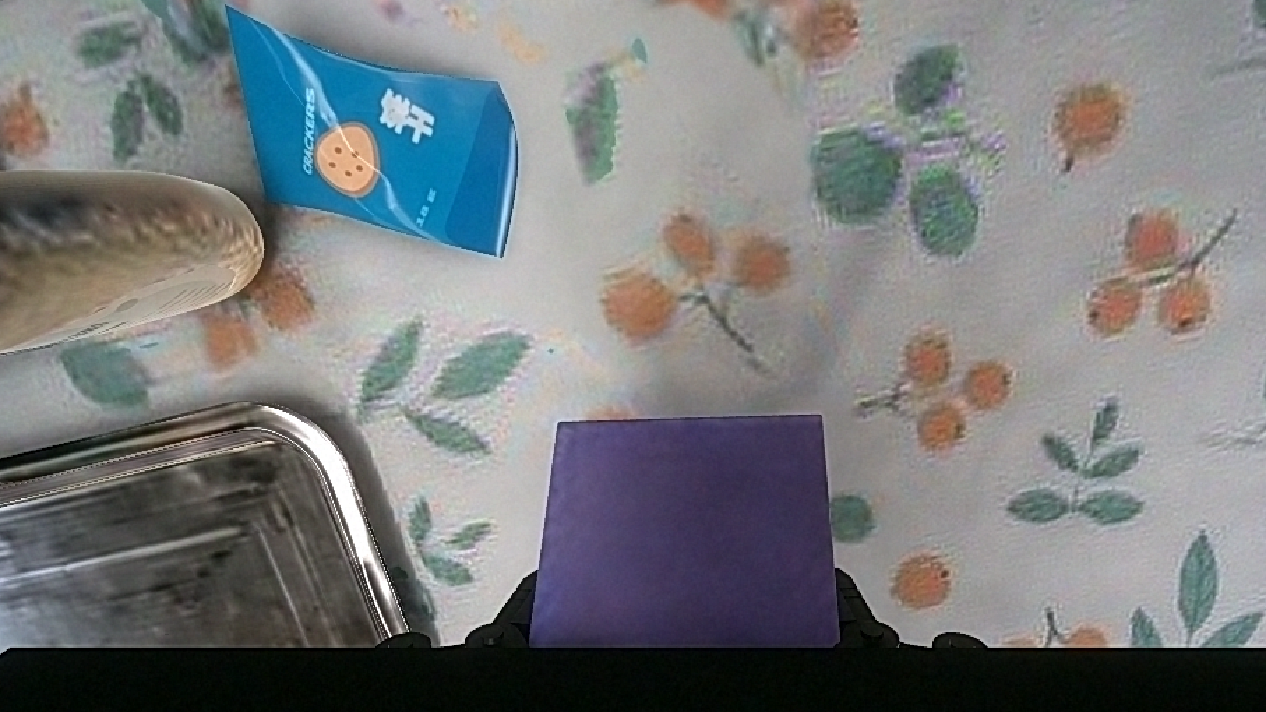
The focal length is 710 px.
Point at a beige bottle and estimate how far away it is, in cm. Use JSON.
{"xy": [31, 296], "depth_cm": 17.3}
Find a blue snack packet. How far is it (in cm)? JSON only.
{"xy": [426, 164], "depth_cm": 24.8}
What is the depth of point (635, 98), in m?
0.256
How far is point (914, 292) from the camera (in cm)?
27.4
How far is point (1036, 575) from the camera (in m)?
0.303
